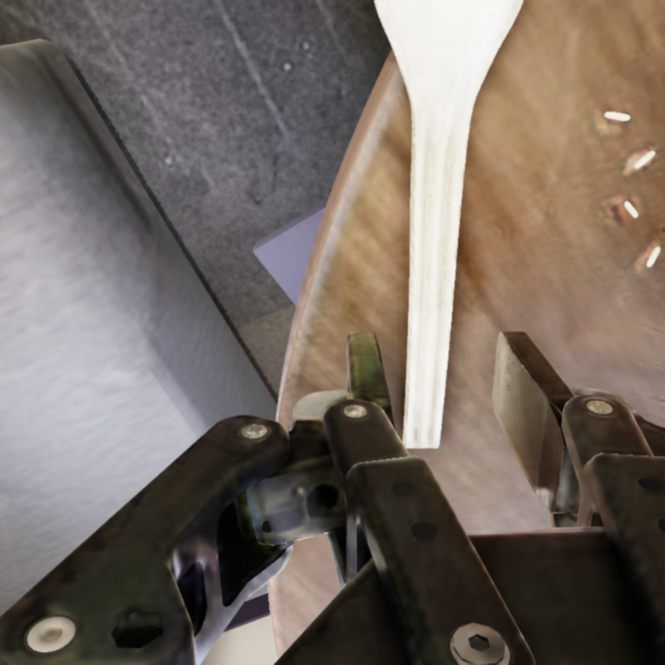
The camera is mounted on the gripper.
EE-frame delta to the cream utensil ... 0 centimeters to the right, then 7 centimeters up, then 1 centimeter forward.
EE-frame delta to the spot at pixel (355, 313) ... 2 centimeters to the left, then 1 centimeter up, then 2 centimeters forward.
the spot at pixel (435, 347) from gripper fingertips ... 2 centimeters.
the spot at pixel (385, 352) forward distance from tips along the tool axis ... 2 centimeters.
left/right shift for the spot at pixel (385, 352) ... 1 centimeter to the left.
